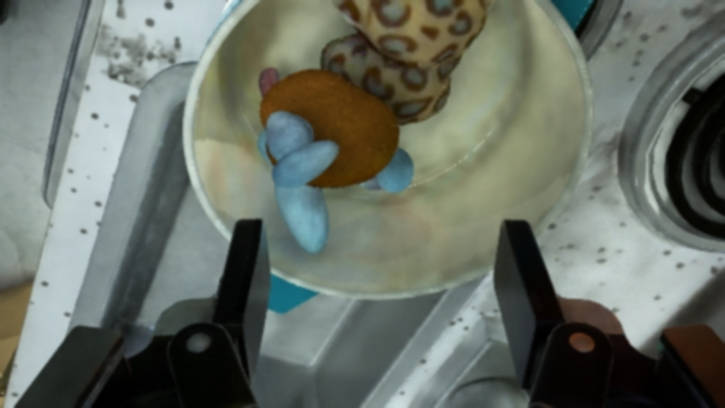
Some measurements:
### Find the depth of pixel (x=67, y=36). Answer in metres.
Around 0.826 m

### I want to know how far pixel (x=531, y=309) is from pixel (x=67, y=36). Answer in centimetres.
Around 83.9 cm

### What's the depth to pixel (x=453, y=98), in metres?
Around 0.250 m

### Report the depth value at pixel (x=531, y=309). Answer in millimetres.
Around 134 mm

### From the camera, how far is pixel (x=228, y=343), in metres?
Around 0.122 m

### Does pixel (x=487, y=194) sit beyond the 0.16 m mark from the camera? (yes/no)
Yes

